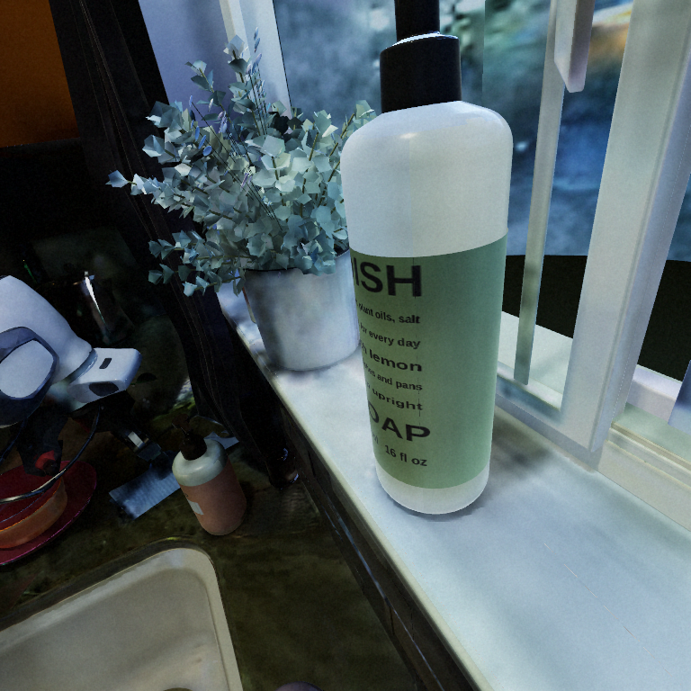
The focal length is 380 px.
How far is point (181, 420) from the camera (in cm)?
45.3
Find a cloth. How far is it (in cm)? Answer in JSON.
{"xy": [157, 484], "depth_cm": 60.8}
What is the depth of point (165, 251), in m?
0.289
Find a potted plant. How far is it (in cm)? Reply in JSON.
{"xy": [280, 232], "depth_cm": 29.7}
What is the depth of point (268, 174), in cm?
23.4
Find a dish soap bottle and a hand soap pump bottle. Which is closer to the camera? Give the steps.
Dish soap bottle: at (433, 293), depth ≈ 13.6 cm
Hand soap pump bottle: at (197, 479), depth ≈ 46.4 cm
Compare the depths: 13.6 < 46.4
Closer: dish soap bottle
